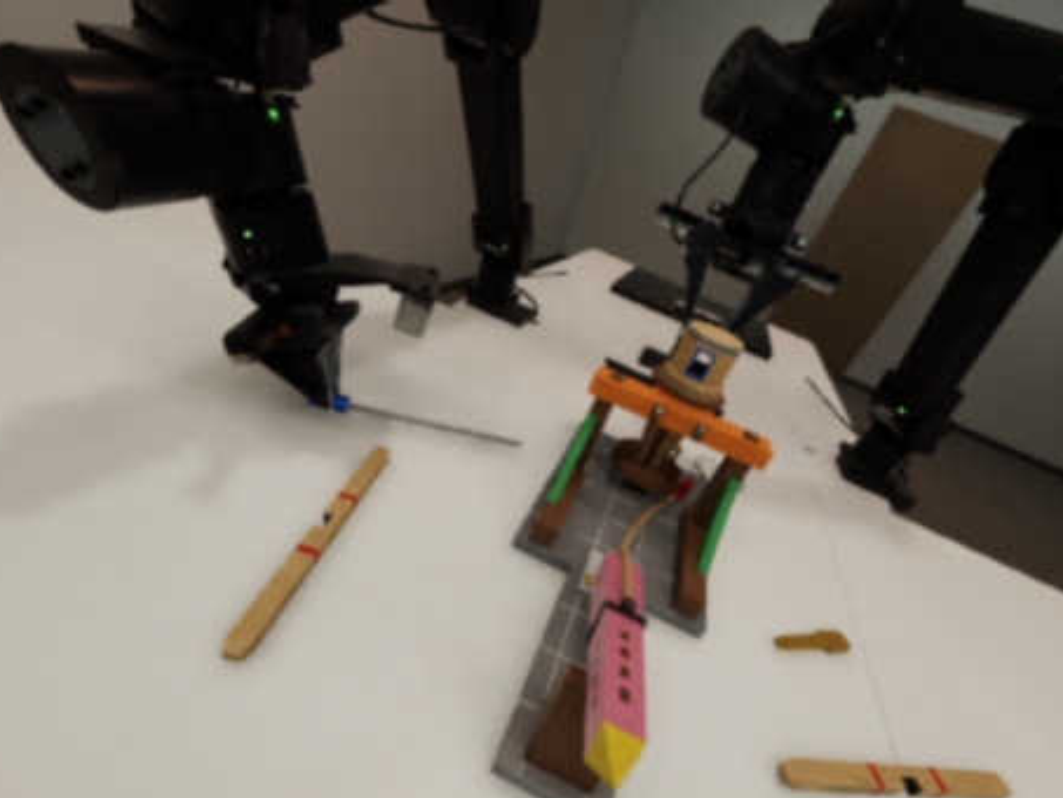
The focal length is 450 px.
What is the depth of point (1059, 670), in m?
0.415
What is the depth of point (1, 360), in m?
0.307
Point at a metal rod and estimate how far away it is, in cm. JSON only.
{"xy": [341, 407], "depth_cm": 35.7}
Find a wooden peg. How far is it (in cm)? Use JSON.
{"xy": [831, 637], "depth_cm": 34.2}
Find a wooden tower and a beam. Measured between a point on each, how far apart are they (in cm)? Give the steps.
Wooden tower: pixel (698, 336), depth ~ 32.5 cm
Beam: pixel (684, 414), depth ~ 32.4 cm
Offset in the image plane ~ 5.7 cm
Depth offset = 32.5 - 32.4 = 0.1 cm
Distance = sqrt(offset in the image plane**2 + depth offset**2) = sqrt(5.7**2 + 0.1**2) = 5.7 cm
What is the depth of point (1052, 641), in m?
0.450
